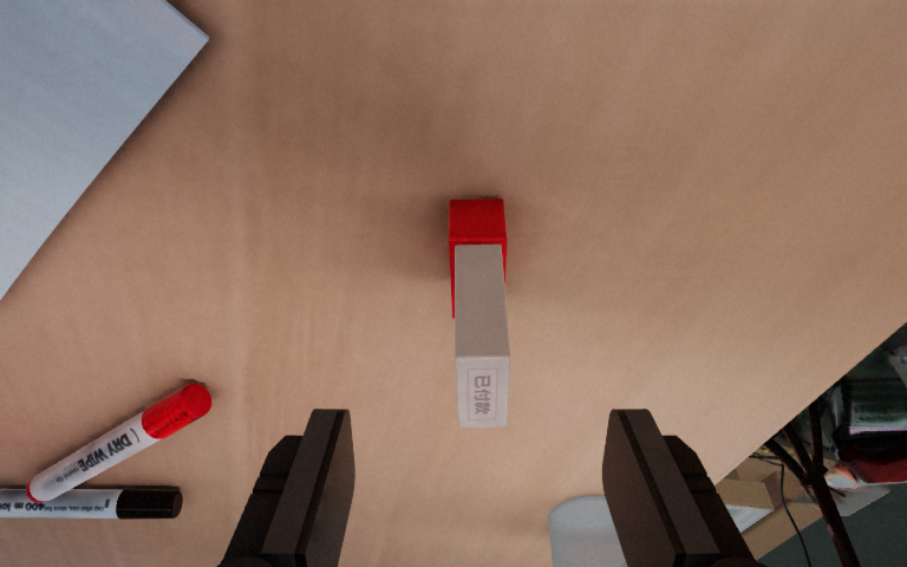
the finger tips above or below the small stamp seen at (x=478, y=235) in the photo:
Below.
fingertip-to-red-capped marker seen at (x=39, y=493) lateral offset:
22.8 centimeters to the left.
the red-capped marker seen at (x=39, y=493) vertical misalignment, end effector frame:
15.6 centimeters down.
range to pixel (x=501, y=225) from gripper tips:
8.7 centimeters.
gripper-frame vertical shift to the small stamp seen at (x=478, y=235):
1.7 centimeters up.
